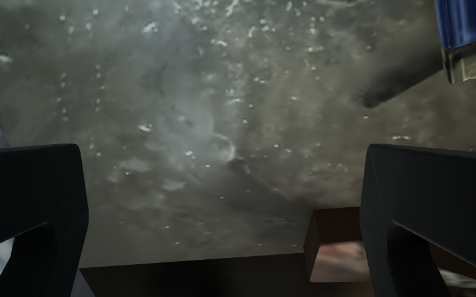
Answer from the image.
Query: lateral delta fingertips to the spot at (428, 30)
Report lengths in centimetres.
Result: 8.9 cm to the right to line up with the spot at (428, 30).
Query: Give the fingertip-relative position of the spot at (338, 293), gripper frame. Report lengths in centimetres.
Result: Move 6.2 cm to the right, 16.3 cm down and 16.6 cm forward.
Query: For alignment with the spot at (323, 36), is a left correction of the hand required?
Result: nope
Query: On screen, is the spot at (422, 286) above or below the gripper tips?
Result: In the image, the spot at (422, 286) is below the gripper tips.
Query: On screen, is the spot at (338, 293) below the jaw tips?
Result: Yep.
